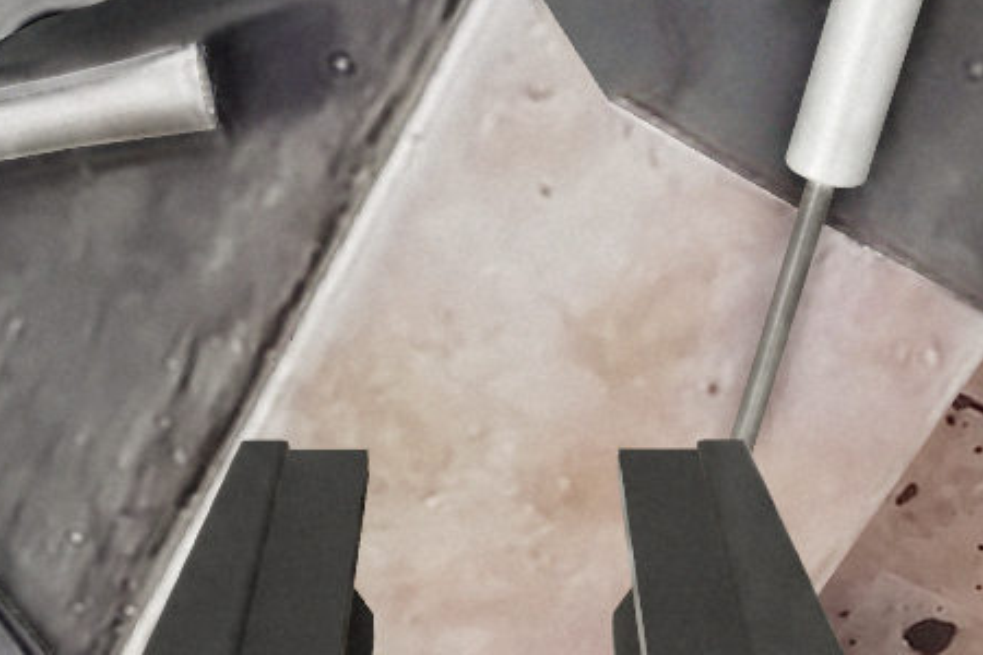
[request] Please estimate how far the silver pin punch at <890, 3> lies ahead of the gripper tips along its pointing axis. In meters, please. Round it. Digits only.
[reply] 0.09
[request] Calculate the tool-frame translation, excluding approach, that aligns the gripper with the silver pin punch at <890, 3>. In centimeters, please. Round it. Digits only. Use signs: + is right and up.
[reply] (5, 3)
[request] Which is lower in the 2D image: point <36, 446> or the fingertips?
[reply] the fingertips
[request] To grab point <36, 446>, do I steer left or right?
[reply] left
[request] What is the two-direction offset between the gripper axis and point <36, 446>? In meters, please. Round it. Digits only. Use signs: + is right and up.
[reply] (-0.07, -0.04)
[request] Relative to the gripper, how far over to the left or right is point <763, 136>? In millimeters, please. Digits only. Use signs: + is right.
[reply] 41
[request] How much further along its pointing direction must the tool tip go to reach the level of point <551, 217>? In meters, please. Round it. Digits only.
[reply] 0.10
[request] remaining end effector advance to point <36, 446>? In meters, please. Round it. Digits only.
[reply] 0.10
